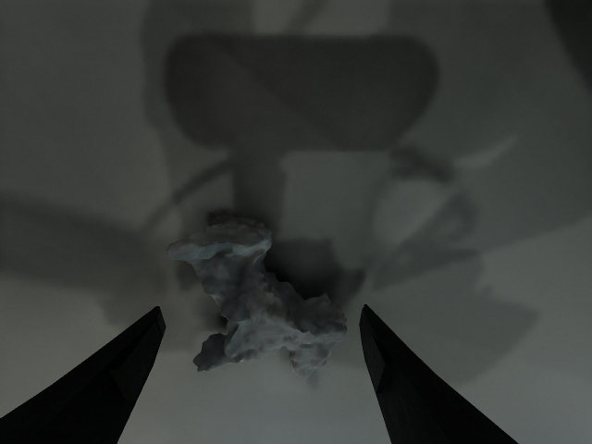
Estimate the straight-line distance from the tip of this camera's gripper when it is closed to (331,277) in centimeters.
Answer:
3.4

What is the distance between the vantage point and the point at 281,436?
17.3cm

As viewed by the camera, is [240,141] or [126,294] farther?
[126,294]

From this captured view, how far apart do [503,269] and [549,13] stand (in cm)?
9.3

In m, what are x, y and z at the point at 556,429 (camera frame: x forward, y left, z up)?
(0.180, -0.193, -0.154)

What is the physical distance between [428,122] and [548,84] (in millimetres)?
38

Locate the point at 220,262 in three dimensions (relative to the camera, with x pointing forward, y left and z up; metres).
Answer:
(0.086, 0.027, -0.014)

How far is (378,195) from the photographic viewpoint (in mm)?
92

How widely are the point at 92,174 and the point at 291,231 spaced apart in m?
0.074

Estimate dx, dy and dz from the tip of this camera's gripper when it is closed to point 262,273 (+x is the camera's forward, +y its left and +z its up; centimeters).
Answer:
(-1.2, -0.1, 2.1)

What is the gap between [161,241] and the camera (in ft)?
0.323

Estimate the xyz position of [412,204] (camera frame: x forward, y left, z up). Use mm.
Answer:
(94, -45, 7)

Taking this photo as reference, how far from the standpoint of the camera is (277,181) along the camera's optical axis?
3.49 inches

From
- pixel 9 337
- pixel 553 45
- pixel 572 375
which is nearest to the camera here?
pixel 553 45

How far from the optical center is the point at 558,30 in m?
0.070

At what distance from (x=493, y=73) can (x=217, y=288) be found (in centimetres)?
11.4

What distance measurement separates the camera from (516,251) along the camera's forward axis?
105 millimetres

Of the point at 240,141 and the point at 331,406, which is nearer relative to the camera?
the point at 240,141

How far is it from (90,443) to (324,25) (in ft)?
0.448

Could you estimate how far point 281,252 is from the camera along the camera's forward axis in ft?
0.337

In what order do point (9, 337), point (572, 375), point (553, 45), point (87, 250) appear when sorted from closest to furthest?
point (553, 45) → point (87, 250) → point (9, 337) → point (572, 375)

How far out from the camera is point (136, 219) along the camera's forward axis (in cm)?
9.4

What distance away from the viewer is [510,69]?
7.5 centimetres

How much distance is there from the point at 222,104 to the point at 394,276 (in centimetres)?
9.8

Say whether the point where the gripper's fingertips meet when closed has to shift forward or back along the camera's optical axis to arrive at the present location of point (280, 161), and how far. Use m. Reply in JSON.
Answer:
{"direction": "back", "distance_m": 0.021}

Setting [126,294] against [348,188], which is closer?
[348,188]

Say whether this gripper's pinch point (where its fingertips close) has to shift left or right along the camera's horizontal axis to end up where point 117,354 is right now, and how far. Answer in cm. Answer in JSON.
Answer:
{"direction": "left", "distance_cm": 4.2}
